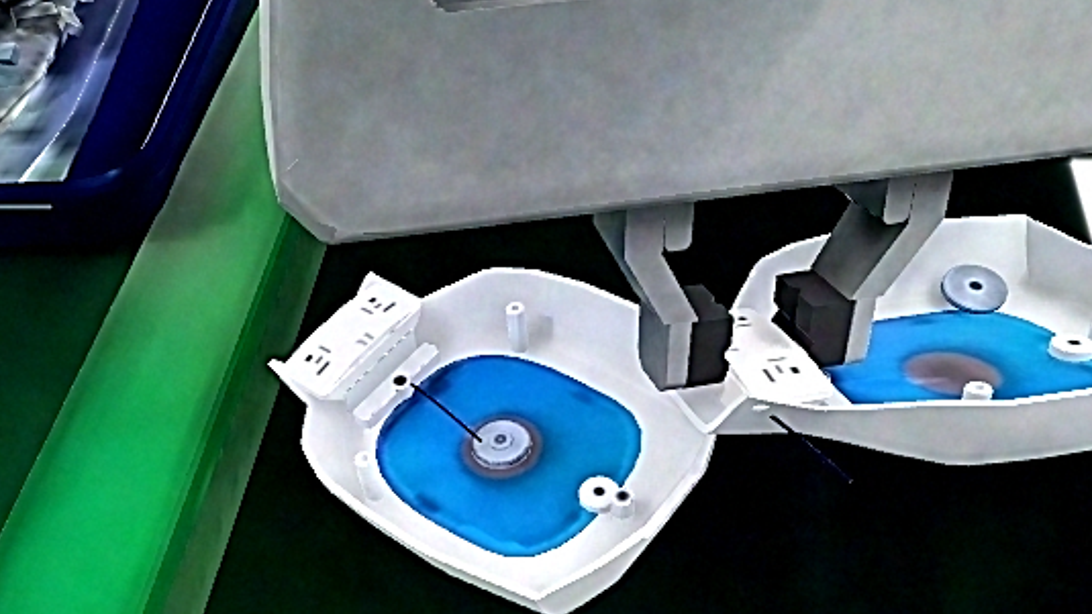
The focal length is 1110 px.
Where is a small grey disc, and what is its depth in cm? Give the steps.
Pixel: (960, 292)
Edges: (941, 289), (1007, 289)
Size in the image = 1007 - 941 = 66 px
Real size ~ 1.6 cm
Depth = focal length * real size / size in the image = 1110 * 1.6 / 66 = 26.9 cm
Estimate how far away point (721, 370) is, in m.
0.24
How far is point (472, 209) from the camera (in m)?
0.20
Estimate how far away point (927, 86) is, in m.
0.20
